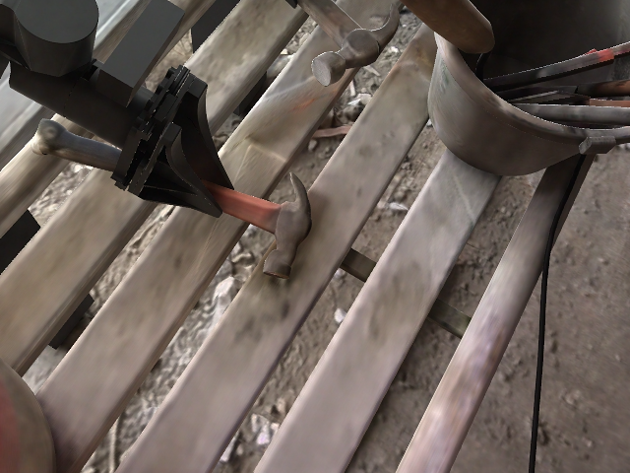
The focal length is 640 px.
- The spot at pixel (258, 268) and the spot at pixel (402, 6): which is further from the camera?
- The spot at pixel (402, 6)
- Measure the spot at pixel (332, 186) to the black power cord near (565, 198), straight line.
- About 9.9 inches
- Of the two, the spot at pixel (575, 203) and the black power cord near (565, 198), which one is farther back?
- The spot at pixel (575, 203)
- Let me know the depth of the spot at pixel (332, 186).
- About 26.7 inches
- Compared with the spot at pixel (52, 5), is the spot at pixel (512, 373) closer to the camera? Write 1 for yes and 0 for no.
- 0
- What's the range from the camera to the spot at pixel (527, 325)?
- About 64.8 inches
